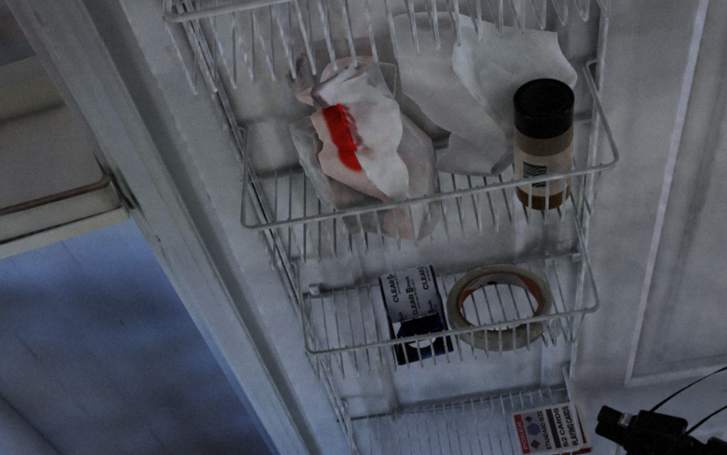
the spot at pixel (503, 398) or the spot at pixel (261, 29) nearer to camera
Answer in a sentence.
Comparing how far the spot at pixel (503, 398) and the spot at pixel (261, 29) are from the camera, the nearer is the spot at pixel (261, 29).
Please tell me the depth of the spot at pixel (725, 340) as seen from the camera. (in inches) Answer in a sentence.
From the lens, the spot at pixel (725, 340) is about 43 inches away.
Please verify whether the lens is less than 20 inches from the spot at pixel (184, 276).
no
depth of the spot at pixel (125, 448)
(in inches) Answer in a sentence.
From the lens, the spot at pixel (125, 448) is about 68 inches away.
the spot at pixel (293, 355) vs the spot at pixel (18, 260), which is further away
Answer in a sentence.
Between the spot at pixel (293, 355) and the spot at pixel (18, 260), the more distant from the lens is the spot at pixel (18, 260).
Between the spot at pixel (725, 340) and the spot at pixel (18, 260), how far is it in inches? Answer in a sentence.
Taking depth into account, the spot at pixel (18, 260) and the spot at pixel (725, 340) are 40 inches apart.
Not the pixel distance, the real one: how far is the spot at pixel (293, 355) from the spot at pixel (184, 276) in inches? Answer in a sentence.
Measured in 3D, the distance from the spot at pixel (293, 355) to the spot at pixel (184, 276) is 7 inches.
